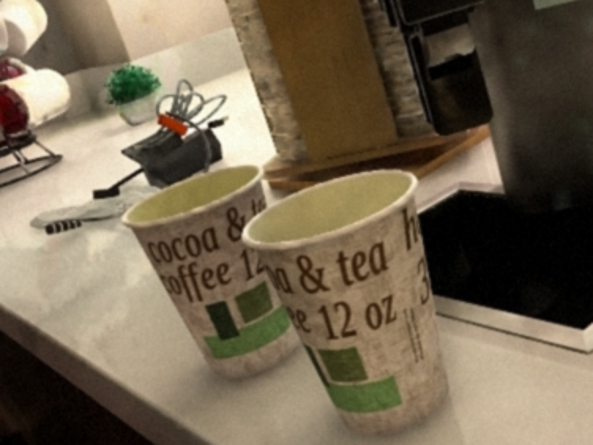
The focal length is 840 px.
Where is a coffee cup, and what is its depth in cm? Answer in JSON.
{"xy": [355, 292], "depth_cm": 38.1}
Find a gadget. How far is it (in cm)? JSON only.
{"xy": [161, 149], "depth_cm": 107.0}
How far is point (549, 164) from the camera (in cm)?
60.2
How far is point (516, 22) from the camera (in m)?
0.569
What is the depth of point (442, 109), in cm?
29.4
